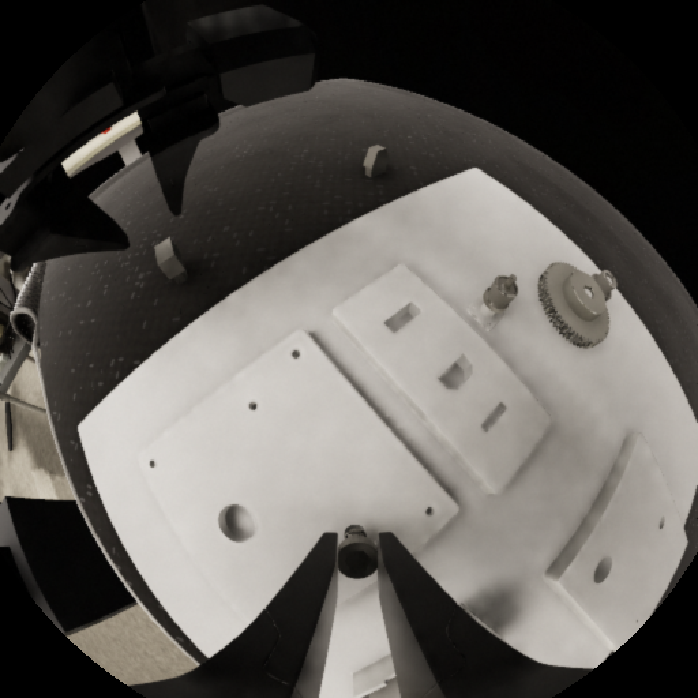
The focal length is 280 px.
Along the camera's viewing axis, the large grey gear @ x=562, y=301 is 5.3 inches out.
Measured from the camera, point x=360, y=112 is 10.6 inches away.
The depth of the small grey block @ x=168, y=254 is 5.4 inches.
